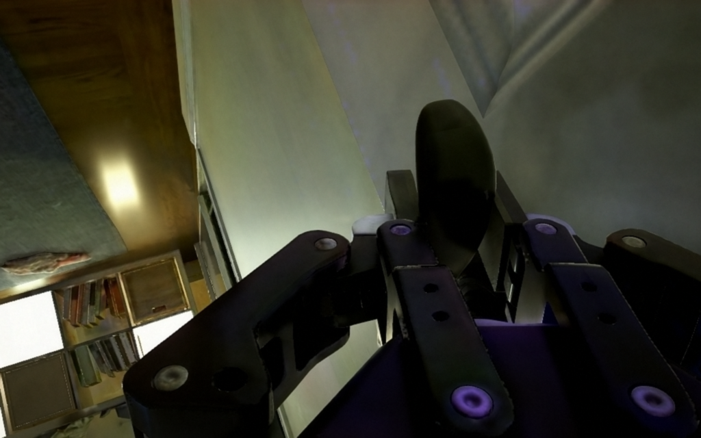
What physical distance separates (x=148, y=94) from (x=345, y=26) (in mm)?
1470

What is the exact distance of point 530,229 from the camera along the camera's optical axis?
0.125 m

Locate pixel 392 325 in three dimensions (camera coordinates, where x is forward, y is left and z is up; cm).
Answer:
(10.4, -0.8, -2.1)

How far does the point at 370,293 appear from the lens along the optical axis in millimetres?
129

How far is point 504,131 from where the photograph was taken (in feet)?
0.625

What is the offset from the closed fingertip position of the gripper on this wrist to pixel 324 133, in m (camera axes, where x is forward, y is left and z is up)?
(0.385, 0.057, 0.084)

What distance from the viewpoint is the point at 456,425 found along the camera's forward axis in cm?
7.0

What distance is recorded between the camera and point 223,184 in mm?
1420

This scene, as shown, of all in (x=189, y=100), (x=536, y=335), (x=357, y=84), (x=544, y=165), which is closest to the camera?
(x=536, y=335)

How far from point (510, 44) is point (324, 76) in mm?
336

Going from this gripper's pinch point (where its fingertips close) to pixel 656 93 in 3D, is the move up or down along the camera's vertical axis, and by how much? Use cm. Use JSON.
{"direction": "up", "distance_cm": 2.7}

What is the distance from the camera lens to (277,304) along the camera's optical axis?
0.331 ft

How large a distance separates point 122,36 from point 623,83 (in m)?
1.398

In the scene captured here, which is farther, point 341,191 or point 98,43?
point 98,43

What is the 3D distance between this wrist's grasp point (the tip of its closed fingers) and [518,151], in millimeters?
39

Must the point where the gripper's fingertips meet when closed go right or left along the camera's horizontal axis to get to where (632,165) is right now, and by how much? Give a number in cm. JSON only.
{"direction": "right", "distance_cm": 5.1}

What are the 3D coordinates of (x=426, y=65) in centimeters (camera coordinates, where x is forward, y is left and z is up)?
(22.3, -3.2, 6.5)

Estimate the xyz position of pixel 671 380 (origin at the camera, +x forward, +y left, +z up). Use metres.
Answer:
(0.077, -0.047, -0.024)

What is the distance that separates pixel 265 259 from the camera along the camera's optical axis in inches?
44.30

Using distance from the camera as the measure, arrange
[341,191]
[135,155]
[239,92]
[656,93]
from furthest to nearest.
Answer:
[135,155] → [239,92] → [341,191] → [656,93]

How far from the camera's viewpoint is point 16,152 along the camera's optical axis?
161.0 cm

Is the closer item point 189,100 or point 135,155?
point 189,100

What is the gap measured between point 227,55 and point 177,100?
85.0 cm

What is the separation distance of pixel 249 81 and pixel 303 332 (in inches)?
28.88

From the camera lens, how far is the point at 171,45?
4.631ft

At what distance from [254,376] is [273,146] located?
71.5cm
